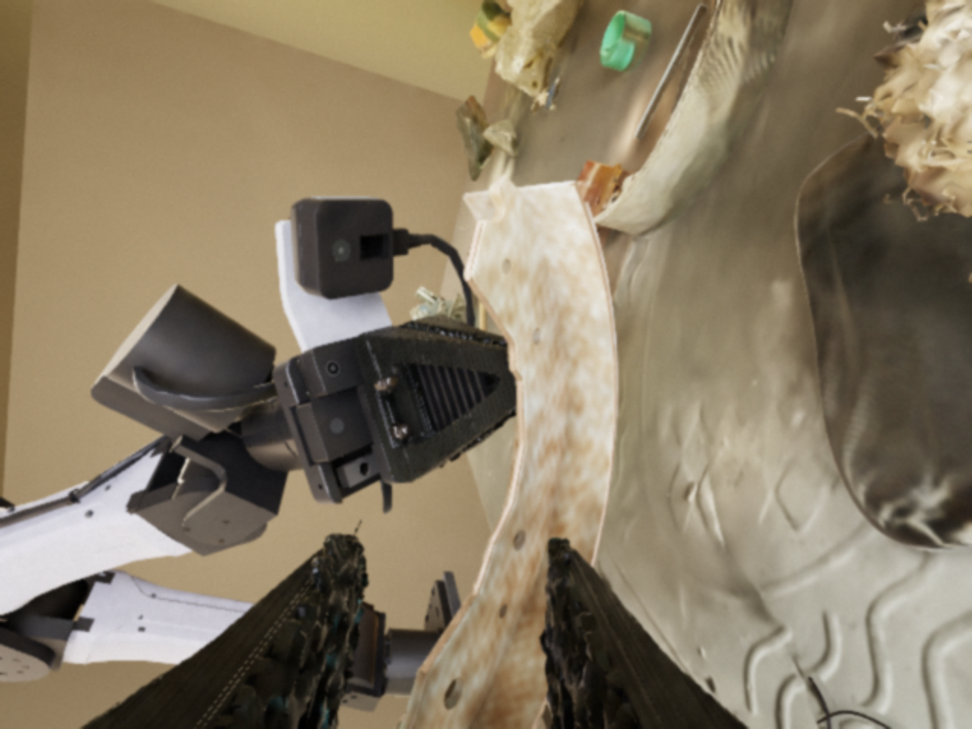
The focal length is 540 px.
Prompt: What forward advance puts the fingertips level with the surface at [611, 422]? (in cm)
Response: 8.9cm

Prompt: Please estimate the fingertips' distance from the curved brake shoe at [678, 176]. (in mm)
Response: 283mm

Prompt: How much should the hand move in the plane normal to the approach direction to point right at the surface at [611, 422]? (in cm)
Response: Right: 4.8cm / down: 2.4cm

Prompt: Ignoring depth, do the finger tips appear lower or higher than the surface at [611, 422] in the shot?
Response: Lower

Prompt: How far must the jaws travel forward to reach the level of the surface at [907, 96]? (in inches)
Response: 2.4in

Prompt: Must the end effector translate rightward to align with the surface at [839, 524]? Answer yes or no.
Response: Yes

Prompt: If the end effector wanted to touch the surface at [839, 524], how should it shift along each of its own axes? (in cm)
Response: Right: 13.6cm / down: 6.6cm / forward: 8.7cm

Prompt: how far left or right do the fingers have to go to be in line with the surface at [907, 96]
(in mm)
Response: Right: 97mm

